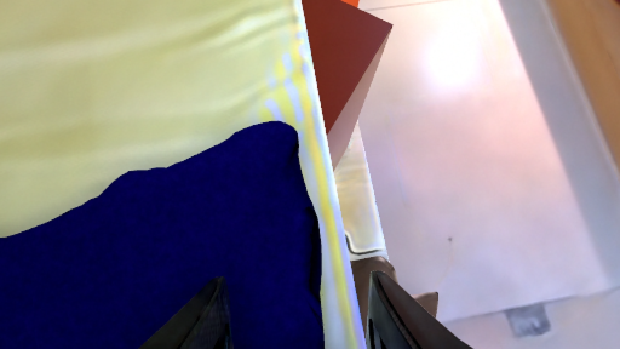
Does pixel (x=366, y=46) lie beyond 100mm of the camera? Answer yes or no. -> Yes
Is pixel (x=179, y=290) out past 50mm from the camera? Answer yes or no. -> Yes
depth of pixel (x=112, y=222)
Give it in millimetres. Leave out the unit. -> 115
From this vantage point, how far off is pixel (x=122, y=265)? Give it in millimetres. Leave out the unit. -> 111
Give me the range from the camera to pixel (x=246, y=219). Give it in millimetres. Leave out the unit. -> 117
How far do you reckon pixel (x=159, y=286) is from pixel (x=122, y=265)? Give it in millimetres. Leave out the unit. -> 14
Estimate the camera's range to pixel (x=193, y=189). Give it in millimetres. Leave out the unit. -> 119
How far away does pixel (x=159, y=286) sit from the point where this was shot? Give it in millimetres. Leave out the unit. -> 110
